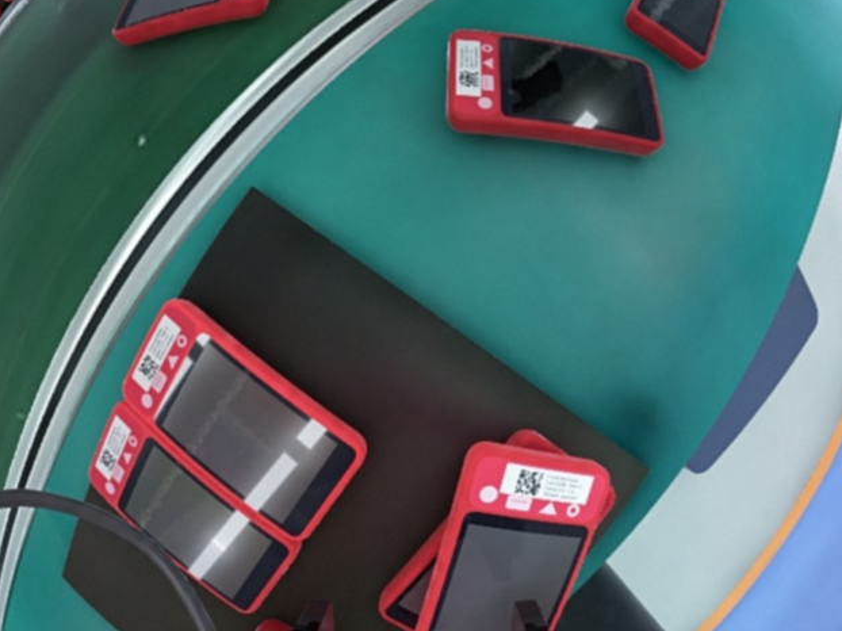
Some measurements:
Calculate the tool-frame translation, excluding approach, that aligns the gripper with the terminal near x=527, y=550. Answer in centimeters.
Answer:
right 4.3cm and up 2.0cm
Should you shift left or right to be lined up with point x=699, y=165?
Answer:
right
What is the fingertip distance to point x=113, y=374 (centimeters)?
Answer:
21.4cm
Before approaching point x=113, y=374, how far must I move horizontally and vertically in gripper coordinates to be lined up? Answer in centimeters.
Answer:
left 18.6cm and up 8.5cm
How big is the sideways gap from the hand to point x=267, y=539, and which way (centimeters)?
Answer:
left 7.4cm
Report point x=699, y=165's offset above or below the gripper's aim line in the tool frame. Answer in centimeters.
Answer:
up 21.4cm
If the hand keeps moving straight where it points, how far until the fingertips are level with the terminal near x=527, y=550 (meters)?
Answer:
0.018m
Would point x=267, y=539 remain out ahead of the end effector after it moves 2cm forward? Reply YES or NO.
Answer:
YES
